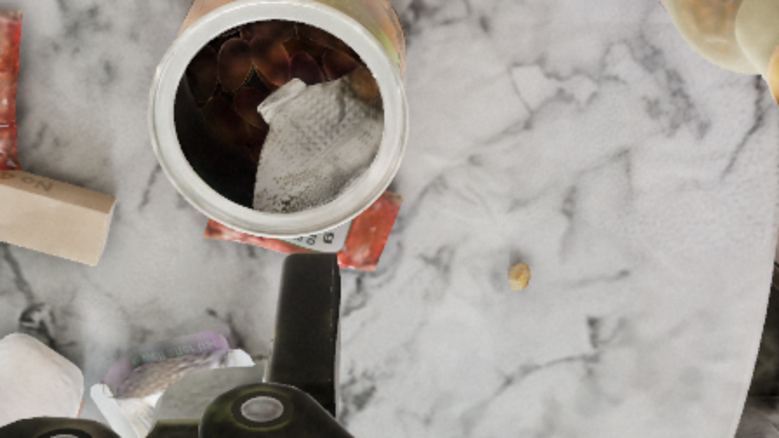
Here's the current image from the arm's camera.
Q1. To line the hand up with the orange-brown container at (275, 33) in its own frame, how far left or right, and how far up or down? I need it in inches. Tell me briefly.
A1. Move the gripper 2.1 inches left and 1.0 inches down.

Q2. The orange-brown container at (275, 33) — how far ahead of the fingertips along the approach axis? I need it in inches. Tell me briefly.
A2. 10.3 inches in the pointing direction.

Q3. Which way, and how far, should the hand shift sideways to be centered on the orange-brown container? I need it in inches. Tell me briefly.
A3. I'd say 2.1 inches left.

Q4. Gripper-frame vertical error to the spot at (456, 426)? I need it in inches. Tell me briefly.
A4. Jog 8.2 inches down.

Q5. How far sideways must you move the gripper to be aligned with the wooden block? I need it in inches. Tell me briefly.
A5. 6.3 inches left, more or less.

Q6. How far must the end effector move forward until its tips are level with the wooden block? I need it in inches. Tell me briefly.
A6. The wooden block is 11.0 inches ahead.

